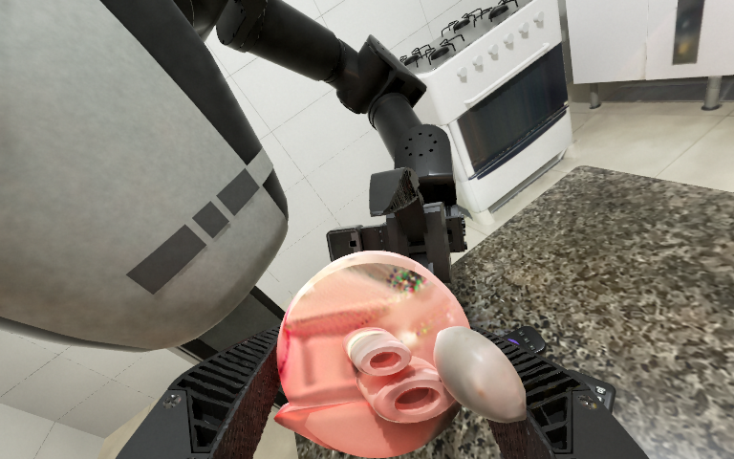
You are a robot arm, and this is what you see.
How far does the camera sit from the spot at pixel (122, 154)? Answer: 19.6cm
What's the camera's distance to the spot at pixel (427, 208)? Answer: 27.4cm
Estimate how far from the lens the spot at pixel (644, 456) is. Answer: 7.3cm
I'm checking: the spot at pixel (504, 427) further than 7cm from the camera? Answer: Yes
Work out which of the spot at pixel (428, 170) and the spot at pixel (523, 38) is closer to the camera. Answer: The spot at pixel (428, 170)
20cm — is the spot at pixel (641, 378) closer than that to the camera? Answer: No
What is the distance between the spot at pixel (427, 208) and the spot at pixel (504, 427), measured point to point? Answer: 19.7cm
